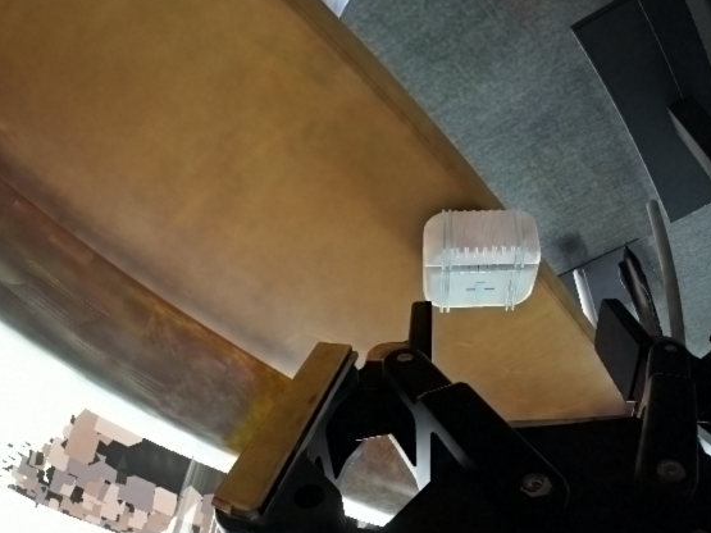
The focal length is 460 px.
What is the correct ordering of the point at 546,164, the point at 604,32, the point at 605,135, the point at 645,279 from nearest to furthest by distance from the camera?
1. the point at 604,32
2. the point at 645,279
3. the point at 605,135
4. the point at 546,164

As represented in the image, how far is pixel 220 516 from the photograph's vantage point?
2.74 inches

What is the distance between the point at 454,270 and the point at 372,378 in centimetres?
7.6

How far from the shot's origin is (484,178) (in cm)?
98.7

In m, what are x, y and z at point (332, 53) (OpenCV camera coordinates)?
(-0.009, -0.071, 0.141)

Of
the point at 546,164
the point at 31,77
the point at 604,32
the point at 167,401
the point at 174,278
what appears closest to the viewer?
the point at 31,77

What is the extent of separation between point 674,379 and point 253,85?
0.16 m

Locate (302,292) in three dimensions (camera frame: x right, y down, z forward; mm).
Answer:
(-27, 14, 236)

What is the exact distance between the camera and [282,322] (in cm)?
25.7

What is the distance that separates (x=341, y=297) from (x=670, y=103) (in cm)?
80.3

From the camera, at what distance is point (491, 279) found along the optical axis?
0.603ft

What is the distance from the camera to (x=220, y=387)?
22.5 cm

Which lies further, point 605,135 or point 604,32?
point 605,135

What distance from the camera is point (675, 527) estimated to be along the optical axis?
5.4cm

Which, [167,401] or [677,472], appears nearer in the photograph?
[677,472]

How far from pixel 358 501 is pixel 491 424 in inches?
9.09

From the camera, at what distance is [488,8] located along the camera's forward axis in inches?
27.81

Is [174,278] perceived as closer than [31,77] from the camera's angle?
No

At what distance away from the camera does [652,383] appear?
3.42 inches

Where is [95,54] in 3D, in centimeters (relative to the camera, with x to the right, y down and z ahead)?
(-10.3, -8.1, 14.5)

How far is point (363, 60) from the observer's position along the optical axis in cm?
15.1

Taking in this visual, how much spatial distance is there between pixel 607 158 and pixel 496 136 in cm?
27.0

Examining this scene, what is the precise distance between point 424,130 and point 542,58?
76.0 cm
